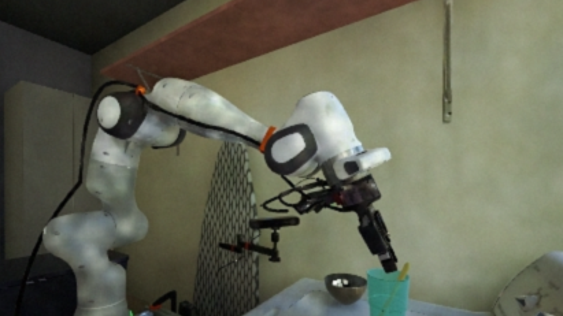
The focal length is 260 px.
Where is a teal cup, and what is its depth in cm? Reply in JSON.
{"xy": [395, 293], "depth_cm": 52.0}
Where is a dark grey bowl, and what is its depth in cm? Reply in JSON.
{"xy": [349, 297], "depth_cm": 68.8}
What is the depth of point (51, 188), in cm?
149.4
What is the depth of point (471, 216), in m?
0.732
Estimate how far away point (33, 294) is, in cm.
83.3
